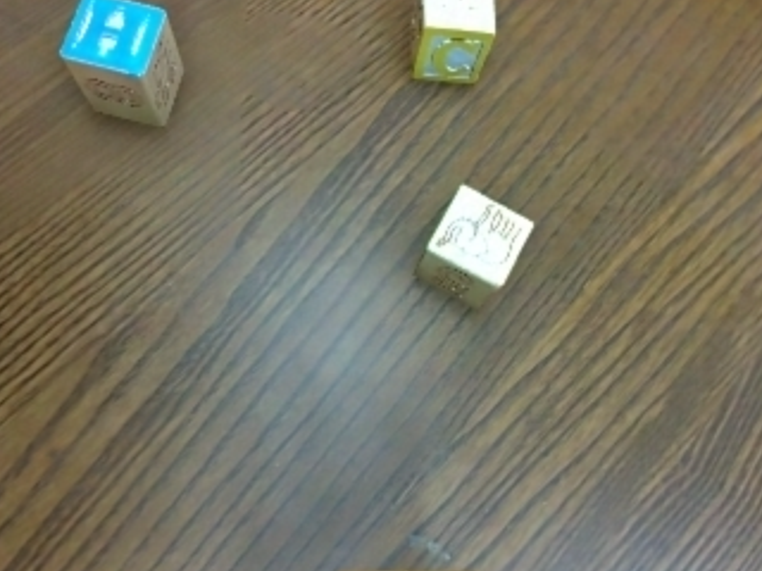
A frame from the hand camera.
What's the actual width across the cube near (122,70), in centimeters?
Approx. 4.5 cm
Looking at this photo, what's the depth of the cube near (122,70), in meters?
Approx. 0.189 m
